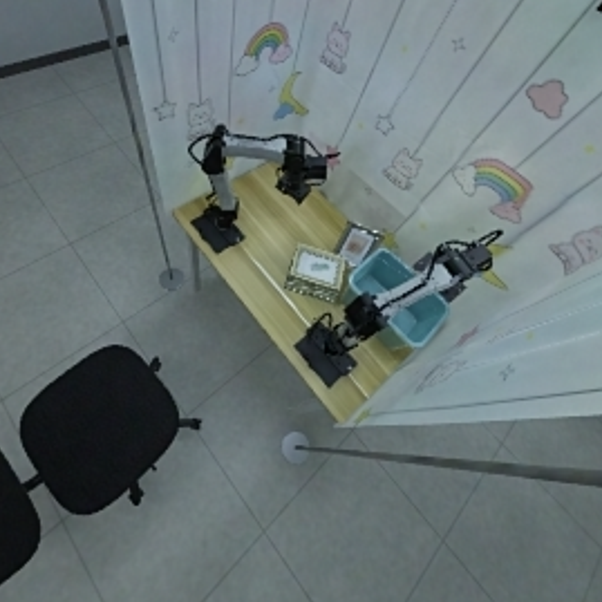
What's the camera's distance to pixel [153, 392]?
Options: 2.57 metres | 5.12 metres | 1.29 metres
1.29 metres
Tell me if pixel [139, 567] is nearer to the camera than 3.6 metres.
Options: No | Yes
Yes
Report the depth value at pixel [370, 571].
Options: 3.02 metres | 1.75 metres
1.75 metres
Can you tell how far pixel [388, 433] is from the camera?
Options: 4.73 metres | 1.27 metres | 3.05 metres | 1.97 metres
1.97 metres
Camera distance of pixel [285, 394]?
Options: 3.09 metres | 1.16 metres | 1.89 metres | 5.04 metres
1.89 metres
Give me the depth of pixel [72, 426].
Options: 1.19 metres | 2.56 metres | 5.48 metres | 0.56 metres
1.19 metres
